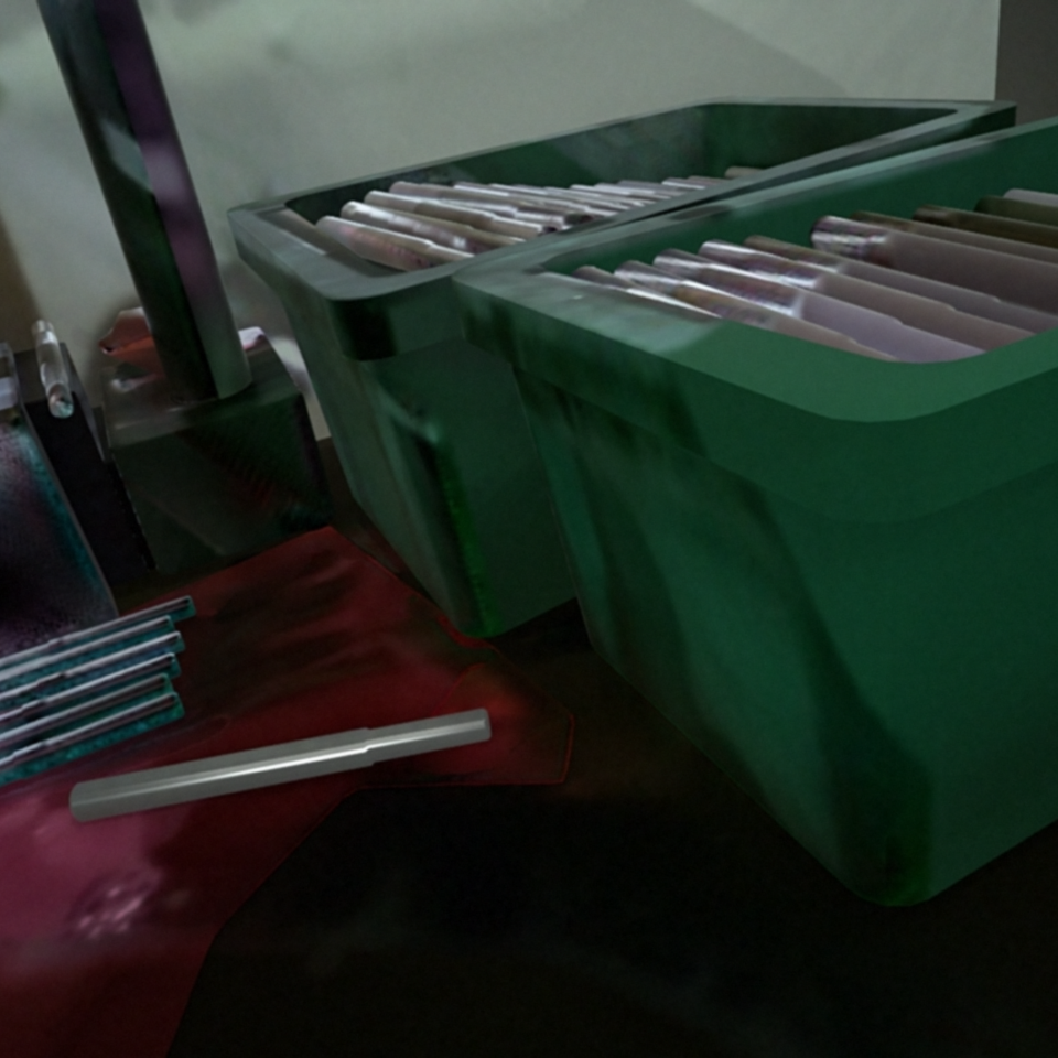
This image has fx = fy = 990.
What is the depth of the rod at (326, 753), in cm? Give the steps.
True span ≈ 12.4 cm
Edge pixels: (69, 804), (489, 722)
Span in pixels = √((489 − 69)² + (804 − 722)²) = 428 px
Depth = focal length × true span ÷ span in pixels = 990 × 12.4 ÷ 428 = 28.7 cm
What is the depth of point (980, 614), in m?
0.19
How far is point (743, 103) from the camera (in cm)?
52.8
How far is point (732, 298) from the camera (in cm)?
25.0
